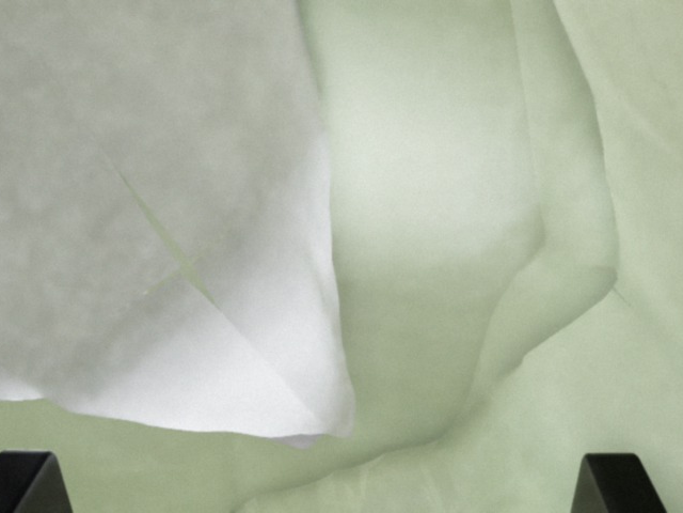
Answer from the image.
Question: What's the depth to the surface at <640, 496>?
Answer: 0.078 metres

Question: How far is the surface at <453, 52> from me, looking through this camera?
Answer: 0.102 metres

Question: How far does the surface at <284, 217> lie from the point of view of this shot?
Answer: 0.087 metres

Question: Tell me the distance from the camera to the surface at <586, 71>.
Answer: 0.089 metres

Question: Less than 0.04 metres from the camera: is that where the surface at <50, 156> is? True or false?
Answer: false

